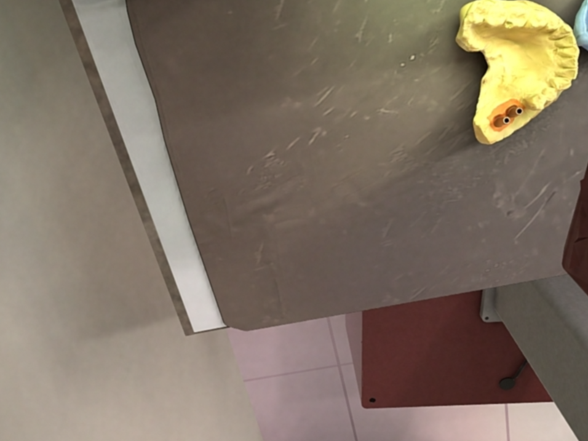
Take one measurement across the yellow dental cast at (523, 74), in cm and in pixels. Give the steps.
Real size ≈ 6.1 cm
Edges: (508, 0), (532, 118)
Size in pixels = sqrt((532 - 508)^2 + (118 - 0)^2) = 120 px
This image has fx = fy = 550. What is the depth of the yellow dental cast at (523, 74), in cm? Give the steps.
Distance from the camera = focal length * real size / size in pixels = 550 * 6.1 / 120 = 28.0 cm
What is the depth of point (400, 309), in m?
0.95
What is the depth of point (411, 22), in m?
0.29
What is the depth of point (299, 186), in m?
0.33
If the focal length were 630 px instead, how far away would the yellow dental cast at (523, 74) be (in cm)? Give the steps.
Distance from the camera = focal length * real size / size in pixels = 630 * 6.1 / 120 = 32.0 cm
